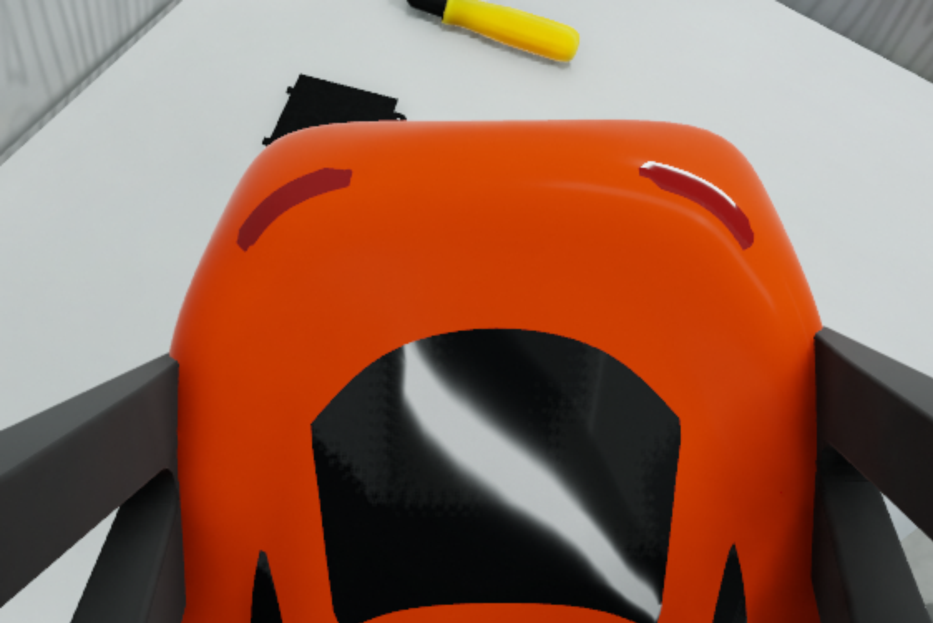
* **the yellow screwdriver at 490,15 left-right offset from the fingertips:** left: 1.7cm
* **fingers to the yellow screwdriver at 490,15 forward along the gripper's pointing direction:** 43.3cm
